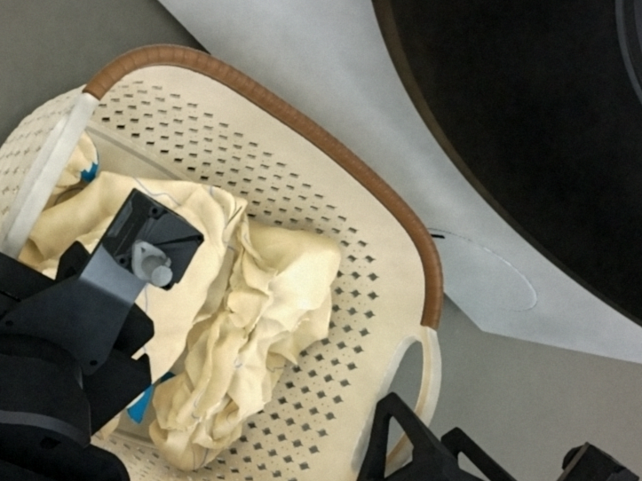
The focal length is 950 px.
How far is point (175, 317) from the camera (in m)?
0.599
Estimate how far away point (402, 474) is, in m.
0.527
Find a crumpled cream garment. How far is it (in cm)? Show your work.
Location: (240, 371)
Edges: (188, 470), (306, 230)
Size in pixels = √((306 - 188)² + (470 - 230)²) = 267 px
Actual size ≈ 18.2 cm
Distance from the camera = focal length × actual size / size in pixels = 950 × 18.2 / 267 = 64.8 cm
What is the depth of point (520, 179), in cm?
47.0
